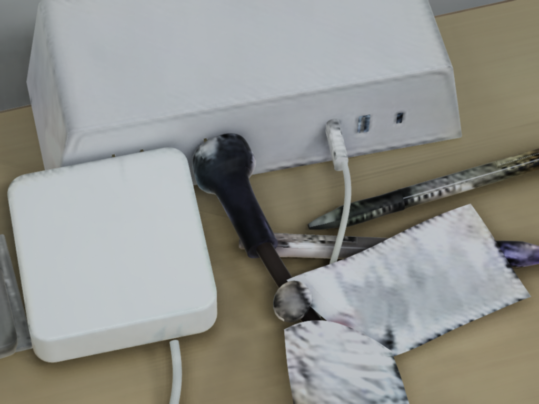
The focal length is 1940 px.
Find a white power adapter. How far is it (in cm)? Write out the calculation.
Location: (91, 270)
Edge pixels: (92, 161), (130, 347)
Size in pixels = √((130 - 92)² + (347 - 161)²) = 190 px
Real size ≈ 8.4 cm
Depth = focal length · real size / size in pixels = 1940 · 8.4 / 190 = 85.8 cm
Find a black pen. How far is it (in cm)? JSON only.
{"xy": [376, 209], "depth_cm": 85.9}
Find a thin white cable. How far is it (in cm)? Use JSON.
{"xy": [336, 138], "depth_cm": 85.3}
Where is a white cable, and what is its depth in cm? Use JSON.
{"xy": [176, 353], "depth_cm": 80.7}
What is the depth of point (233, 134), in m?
0.847
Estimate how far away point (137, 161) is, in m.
0.838
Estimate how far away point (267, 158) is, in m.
0.870
